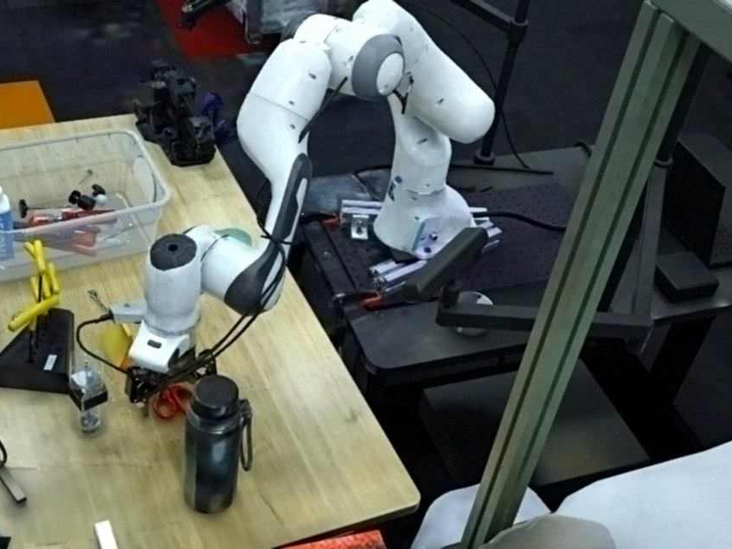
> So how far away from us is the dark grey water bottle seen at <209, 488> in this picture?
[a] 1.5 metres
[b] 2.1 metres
[a] 1.5 metres
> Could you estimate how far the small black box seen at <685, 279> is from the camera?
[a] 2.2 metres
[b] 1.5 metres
[a] 2.2 metres
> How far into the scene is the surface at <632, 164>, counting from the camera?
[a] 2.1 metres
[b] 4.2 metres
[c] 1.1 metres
[c] 1.1 metres
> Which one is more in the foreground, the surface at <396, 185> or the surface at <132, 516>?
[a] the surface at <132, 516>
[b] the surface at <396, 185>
[a] the surface at <132, 516>
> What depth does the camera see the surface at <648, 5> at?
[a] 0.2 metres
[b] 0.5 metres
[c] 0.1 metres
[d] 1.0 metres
[d] 1.0 metres
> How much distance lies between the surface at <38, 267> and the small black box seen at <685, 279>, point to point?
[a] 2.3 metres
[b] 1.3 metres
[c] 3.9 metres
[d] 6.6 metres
[b] 1.3 metres
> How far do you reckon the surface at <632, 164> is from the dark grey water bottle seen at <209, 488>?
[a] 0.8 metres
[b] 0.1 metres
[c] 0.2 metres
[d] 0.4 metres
[a] 0.8 metres
